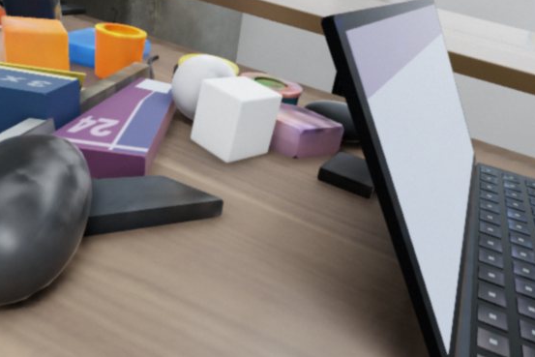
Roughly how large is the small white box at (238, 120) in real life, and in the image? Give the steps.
Actual size ~ 7.1 cm
Endpoints: (196, 109), (273, 129)
Size in pixels = sqrt((273 - 196)**2 + (129 - 109)**2) = 80 px
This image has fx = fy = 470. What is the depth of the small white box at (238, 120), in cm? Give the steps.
Distance from the camera = focal length * actual size / size in pixels = 470 * 7.1 / 80 = 41.7 cm
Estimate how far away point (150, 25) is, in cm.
180.0
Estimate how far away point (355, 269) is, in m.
0.307
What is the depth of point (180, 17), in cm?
194.5
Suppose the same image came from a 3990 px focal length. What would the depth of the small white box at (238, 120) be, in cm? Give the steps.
Distance from the camera = focal length * actual size / size in pixels = 3990 * 7.1 / 80 = 354.1 cm
